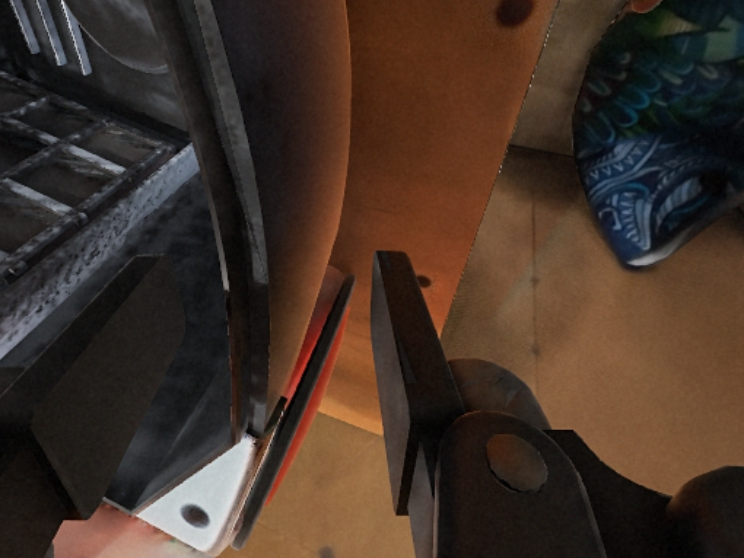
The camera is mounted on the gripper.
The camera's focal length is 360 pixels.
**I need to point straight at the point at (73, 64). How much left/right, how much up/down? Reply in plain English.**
The move is 12 centimeters left and 4 centimeters up.

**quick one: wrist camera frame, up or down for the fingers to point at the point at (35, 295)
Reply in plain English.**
Down, in the image.

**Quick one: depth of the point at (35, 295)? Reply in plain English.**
It's 12 centimeters away.

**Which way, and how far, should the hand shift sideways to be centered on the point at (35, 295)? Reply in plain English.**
Roughly 8 centimeters left.

